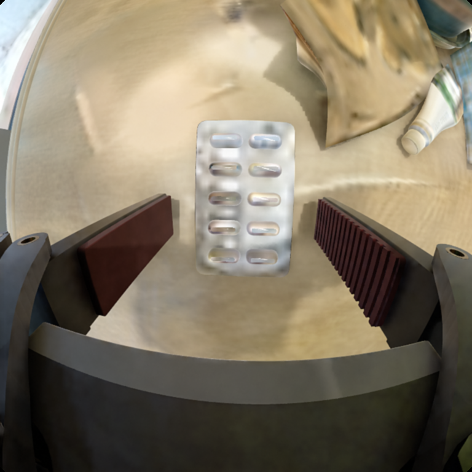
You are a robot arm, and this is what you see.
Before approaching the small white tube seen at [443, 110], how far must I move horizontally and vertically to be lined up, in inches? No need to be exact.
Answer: Right 6 inches; up 3 inches
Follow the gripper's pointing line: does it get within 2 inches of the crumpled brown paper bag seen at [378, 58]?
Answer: Nope
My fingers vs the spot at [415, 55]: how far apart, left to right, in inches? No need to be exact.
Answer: Right 5 inches
